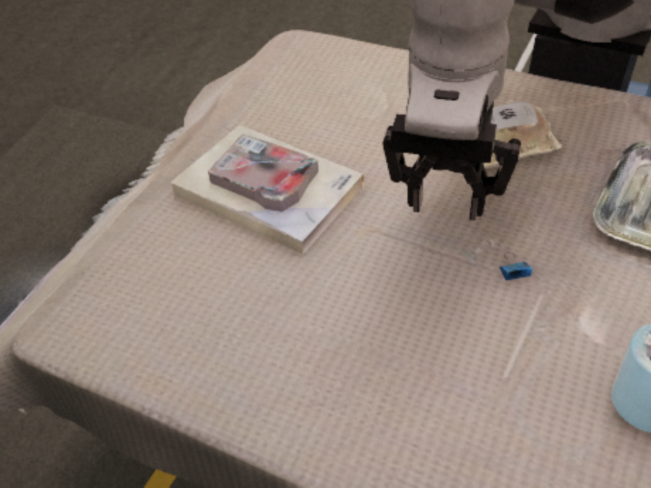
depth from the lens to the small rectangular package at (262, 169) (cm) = 97.4
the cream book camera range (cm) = 93.9
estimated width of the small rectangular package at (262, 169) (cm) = 12.2
